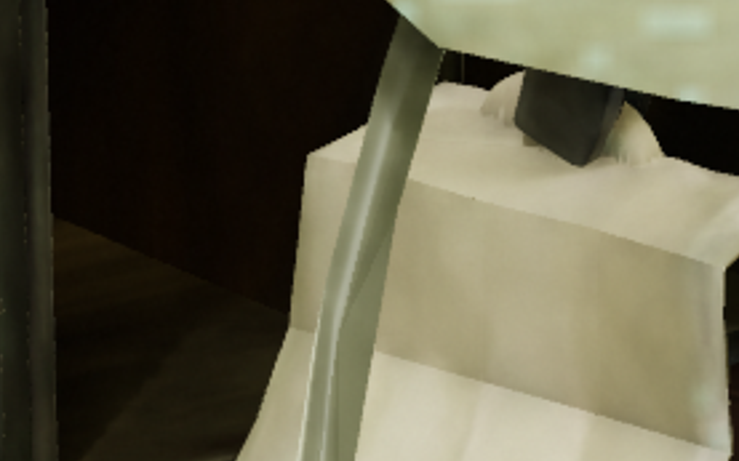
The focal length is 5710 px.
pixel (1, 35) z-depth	1.31 metres.
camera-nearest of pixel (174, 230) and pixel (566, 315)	Pixel (566, 315).
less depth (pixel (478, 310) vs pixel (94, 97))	Pixel (478, 310).
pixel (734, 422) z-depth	1.40 metres.
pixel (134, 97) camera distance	1.50 metres.
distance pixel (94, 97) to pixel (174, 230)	0.05 metres.
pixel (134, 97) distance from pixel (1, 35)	0.20 metres.
